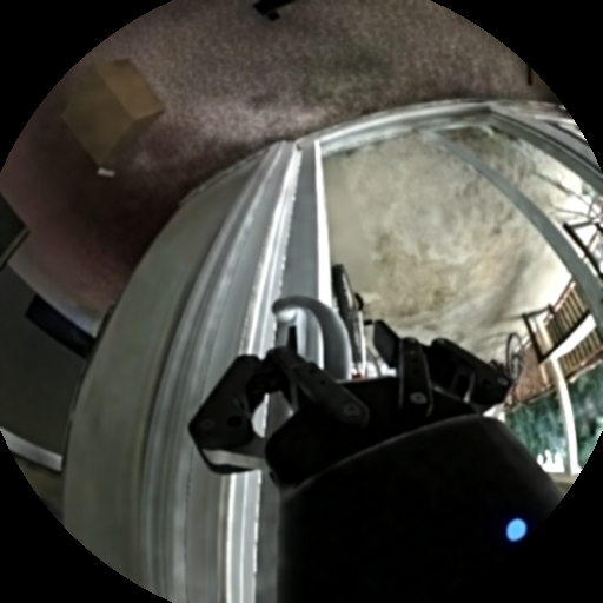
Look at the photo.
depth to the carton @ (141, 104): 50.2 cm.
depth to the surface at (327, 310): 17.9 cm.
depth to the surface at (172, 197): 103.6 cm.
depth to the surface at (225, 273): 31.6 cm.
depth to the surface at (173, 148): 81.0 cm.
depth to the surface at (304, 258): 30.5 cm.
